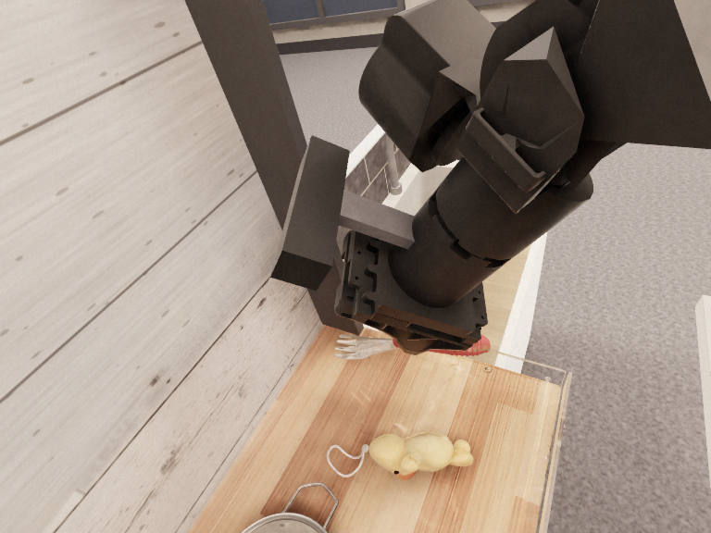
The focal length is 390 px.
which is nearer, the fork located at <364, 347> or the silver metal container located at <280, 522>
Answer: The silver metal container, it seems.
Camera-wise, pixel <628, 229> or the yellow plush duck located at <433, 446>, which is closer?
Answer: That would be the yellow plush duck located at <433, 446>.
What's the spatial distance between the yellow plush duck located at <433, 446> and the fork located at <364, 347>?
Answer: It comes to 0.100m.
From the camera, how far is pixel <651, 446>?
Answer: Depth: 0.820m.
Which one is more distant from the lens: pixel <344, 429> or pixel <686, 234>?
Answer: Pixel <686, 234> lies farther out.
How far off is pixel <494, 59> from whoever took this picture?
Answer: Roughly 0.126m from the viewpoint.
